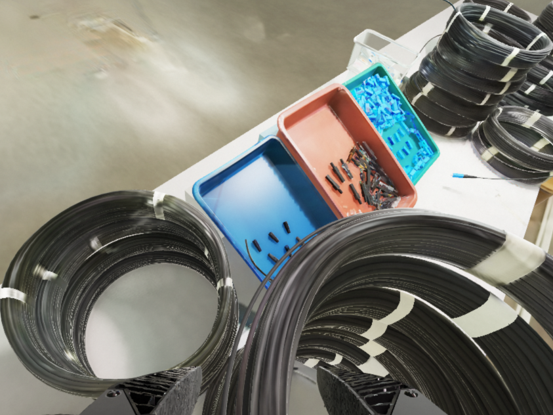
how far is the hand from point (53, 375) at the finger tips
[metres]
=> 0.243
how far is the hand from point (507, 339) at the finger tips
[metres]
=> 0.207
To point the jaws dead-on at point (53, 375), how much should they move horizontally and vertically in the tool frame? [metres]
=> 0.204 left, 0.050 down
